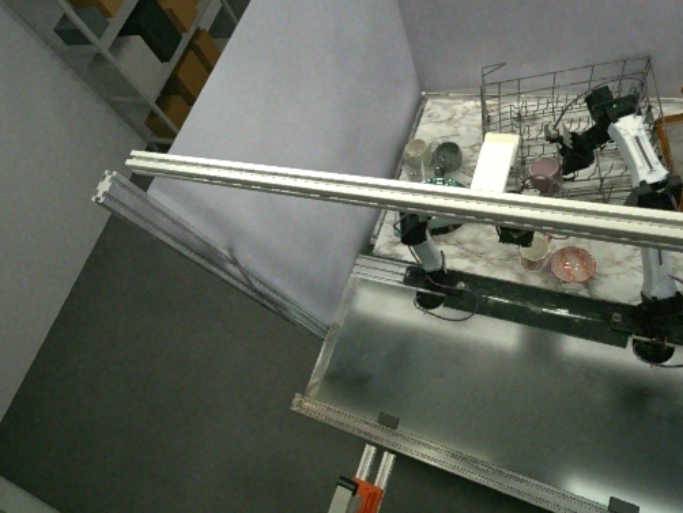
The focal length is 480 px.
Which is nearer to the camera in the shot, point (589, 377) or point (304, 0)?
point (304, 0)

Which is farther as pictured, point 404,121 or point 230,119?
point 404,121

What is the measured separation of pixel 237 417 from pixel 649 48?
7.420 ft

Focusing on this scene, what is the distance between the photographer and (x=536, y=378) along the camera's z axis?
1.398 meters

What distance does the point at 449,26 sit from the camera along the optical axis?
169.8 centimetres

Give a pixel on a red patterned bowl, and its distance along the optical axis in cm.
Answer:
[573,272], 149.2 cm

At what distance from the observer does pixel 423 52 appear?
1829mm

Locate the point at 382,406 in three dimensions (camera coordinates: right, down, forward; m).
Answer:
(0.126, 0.463, 1.488)

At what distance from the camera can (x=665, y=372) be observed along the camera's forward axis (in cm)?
131.7

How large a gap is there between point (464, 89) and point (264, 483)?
1959 millimetres

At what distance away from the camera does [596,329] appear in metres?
1.411

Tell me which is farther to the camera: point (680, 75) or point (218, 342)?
point (218, 342)

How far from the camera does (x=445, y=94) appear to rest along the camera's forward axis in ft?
6.514

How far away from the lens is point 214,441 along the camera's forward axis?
7.962 feet

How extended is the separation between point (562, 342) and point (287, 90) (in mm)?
1033

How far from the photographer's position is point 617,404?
4.313 ft

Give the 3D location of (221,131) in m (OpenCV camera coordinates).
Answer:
(-0.258, -0.266, 1.020)

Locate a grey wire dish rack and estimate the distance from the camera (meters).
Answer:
[487,120], 1.788 meters

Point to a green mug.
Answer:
(444, 165)

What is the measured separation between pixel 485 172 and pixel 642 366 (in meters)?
1.040
